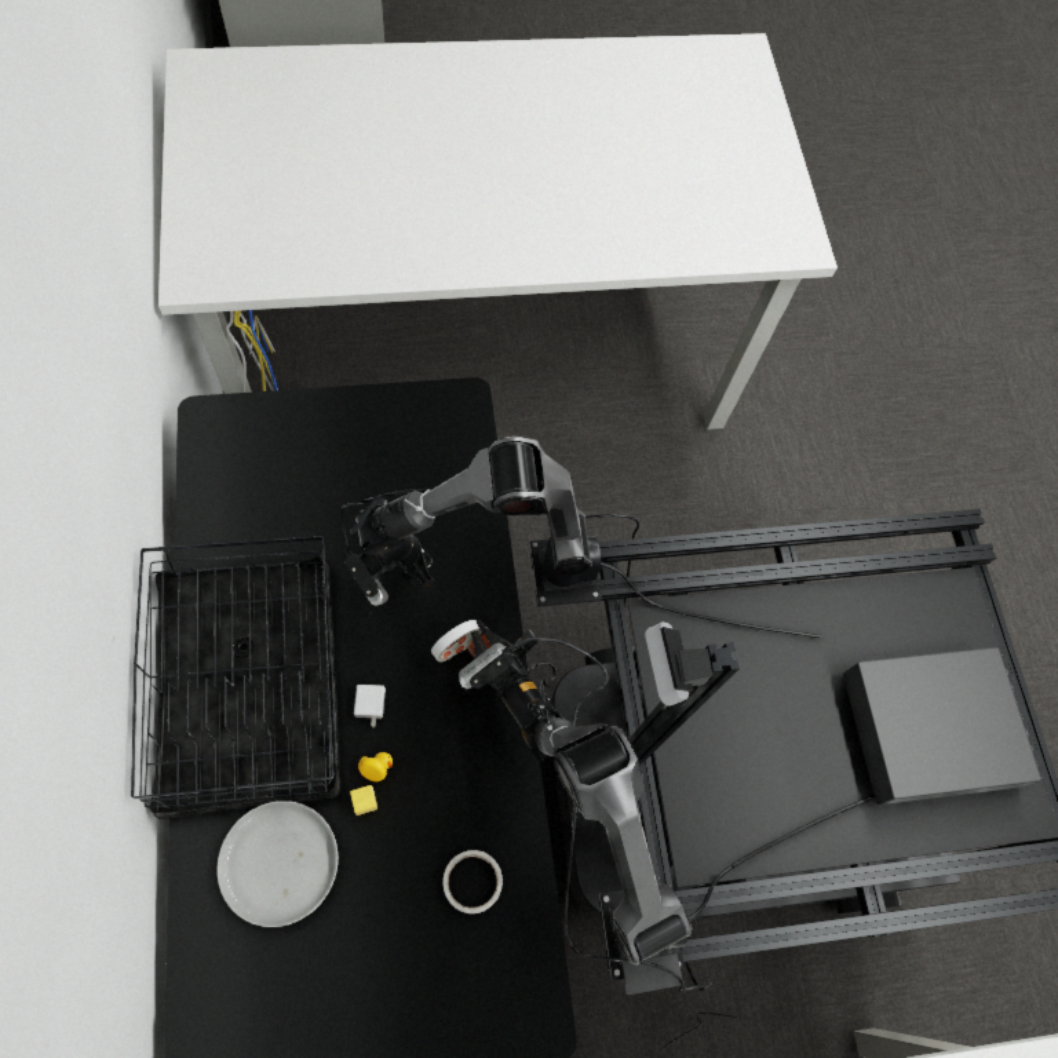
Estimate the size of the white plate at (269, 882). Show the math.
Physical span ≈ 18.6 cm
Edge pixels: (277, 801), (277, 927)
Span in pixels = 927 - 801 = 126 px
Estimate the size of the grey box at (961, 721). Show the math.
Physical span ≈ 27.0 cm
Edge pixels: (858, 734), (1020, 714)
Span in pixels = sqrt((1020 - 858)^2 + (734 - 714)^2) = 163 px
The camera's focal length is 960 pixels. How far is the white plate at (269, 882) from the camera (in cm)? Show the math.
Distance from the camera = focal length * physical span / span in pixels = 960 * 18.6 / 126 = 141.7 cm
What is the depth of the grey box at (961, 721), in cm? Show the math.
Distance from the camera = focal length * physical span / span in pixels = 960 * 27.0 / 163 = 159.0 cm
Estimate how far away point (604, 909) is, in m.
1.483
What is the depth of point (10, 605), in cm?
107.7
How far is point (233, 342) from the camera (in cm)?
215.8
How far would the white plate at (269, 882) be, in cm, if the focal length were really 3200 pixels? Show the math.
Distance from the camera = focal length * physical span / span in pixels = 3200 * 18.6 / 126 = 472.4 cm
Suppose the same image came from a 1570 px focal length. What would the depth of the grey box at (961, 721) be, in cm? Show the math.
Distance from the camera = focal length * physical span / span in pixels = 1570 * 27.0 / 163 = 260.1 cm
